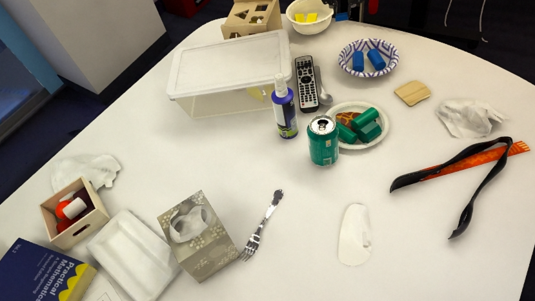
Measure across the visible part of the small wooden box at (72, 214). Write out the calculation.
Physical size ≈ 14.4 cm
Edge pixels: (57, 192), (87, 236)
Size in pixels = √((87 − 57)² + (236 − 192)²) = 53 px
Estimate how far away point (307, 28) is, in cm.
107.0
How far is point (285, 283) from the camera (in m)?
0.686
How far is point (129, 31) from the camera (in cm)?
232.4
